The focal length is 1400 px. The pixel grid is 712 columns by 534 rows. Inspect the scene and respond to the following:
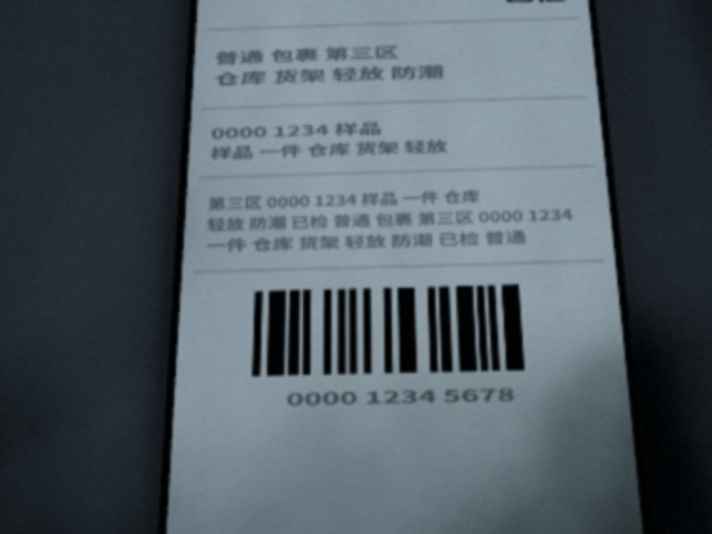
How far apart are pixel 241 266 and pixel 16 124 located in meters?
0.08

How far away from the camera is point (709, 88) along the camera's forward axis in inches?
11.26

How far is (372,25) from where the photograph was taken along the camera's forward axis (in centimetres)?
26.4

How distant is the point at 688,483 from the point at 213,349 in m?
0.09

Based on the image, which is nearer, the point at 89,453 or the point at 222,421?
the point at 222,421

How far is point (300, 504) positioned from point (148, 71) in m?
0.12

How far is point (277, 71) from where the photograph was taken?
0.856 feet

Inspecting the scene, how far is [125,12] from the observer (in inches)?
12.07

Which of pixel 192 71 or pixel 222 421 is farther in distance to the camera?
pixel 192 71

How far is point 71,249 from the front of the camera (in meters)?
0.28

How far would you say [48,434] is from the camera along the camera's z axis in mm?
259

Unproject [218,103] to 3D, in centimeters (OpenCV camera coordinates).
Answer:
(-2.5, -3.0, 25.9)

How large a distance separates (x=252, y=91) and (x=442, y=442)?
76mm

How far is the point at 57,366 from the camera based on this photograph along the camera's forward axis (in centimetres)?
26.6

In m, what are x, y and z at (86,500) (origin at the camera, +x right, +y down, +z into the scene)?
(-0.048, 0.042, 0.253)

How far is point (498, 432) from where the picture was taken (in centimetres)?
22.6
